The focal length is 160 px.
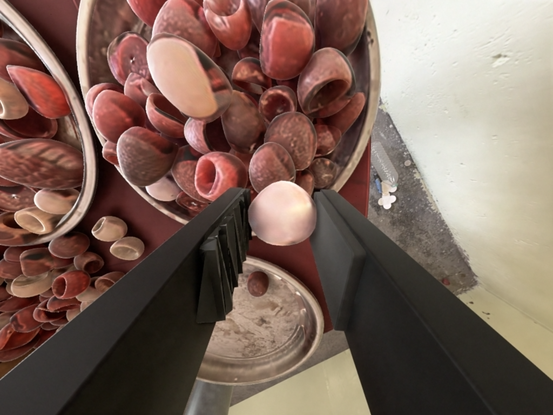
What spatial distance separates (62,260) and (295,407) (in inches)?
74.68

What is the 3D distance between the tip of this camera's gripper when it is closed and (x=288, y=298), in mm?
215

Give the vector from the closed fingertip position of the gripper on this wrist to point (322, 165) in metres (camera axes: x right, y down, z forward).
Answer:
(0.041, -0.044, 0.069)

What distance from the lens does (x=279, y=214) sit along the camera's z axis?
0.210ft

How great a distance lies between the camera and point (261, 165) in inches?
4.16

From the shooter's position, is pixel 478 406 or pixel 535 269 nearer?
pixel 478 406

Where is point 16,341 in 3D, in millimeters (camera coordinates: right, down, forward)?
(-357, 184, 224)

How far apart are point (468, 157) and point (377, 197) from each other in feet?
1.25

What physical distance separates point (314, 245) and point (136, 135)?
142mm

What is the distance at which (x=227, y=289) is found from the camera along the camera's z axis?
47mm

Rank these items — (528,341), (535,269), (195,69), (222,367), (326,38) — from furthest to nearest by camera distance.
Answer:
(528,341), (535,269), (222,367), (326,38), (195,69)

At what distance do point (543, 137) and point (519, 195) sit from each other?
23.9cm

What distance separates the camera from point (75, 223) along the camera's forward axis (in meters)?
0.19

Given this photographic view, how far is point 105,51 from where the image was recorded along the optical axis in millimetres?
144

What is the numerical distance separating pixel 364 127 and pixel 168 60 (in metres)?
0.15

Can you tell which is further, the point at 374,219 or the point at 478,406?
the point at 374,219

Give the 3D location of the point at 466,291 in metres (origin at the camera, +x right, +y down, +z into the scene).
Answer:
(1.339, 0.592, 1.150)

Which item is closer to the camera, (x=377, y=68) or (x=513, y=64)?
(x=377, y=68)

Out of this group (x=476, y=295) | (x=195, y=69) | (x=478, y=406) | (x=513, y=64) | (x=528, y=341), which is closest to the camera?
(x=478, y=406)

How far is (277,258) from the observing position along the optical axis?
229mm

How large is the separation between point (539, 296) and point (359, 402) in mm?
1148

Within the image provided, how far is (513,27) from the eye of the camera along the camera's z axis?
1.106 feet

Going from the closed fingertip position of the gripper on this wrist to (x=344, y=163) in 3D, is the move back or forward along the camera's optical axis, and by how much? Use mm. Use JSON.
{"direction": "forward", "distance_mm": 80}

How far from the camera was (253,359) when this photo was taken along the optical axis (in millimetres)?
295

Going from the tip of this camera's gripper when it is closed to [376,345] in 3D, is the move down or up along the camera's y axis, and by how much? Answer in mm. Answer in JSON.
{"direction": "down", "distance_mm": 22}

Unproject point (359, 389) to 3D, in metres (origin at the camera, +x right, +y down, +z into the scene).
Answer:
(0.576, 1.254, 1.125)

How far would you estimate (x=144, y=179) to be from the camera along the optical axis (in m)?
0.13
